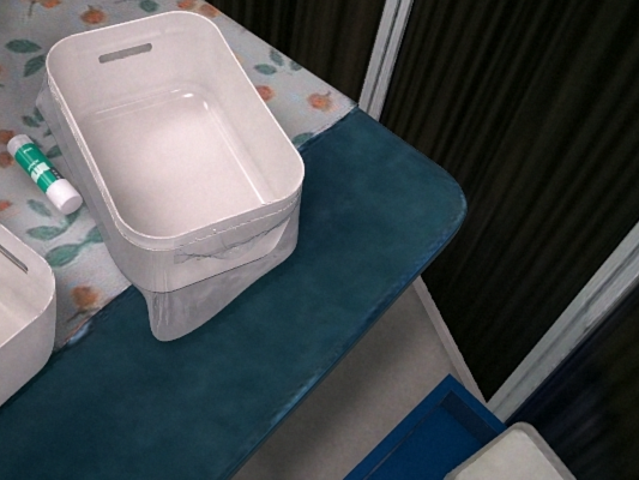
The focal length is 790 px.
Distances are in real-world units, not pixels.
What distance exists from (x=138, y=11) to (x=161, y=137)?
0.210m

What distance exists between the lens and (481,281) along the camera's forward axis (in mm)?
1340

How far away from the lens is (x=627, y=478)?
1155 mm

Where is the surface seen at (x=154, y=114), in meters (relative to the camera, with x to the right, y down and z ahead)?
(-0.170, -0.129, 0.813)

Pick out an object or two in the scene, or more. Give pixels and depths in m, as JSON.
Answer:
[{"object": "white basin", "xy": [178, 171], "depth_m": 0.778}]

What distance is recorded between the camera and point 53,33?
34.77 inches

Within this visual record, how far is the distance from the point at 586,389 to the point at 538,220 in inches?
9.86

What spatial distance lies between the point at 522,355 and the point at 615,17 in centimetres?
56.8

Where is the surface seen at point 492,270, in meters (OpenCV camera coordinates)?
(0.282, 0.050, 1.298)

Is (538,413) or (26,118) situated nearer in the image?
(26,118)

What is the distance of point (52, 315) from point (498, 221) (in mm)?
803

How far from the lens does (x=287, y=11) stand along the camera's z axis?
1.466 m

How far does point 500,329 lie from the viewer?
1316 millimetres

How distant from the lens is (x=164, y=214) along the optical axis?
2.456 ft

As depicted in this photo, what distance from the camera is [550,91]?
105.1 cm

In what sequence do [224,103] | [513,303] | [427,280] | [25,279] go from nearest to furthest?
[25,279] < [224,103] < [513,303] < [427,280]

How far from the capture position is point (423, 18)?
132.7cm

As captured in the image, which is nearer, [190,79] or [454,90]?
[190,79]
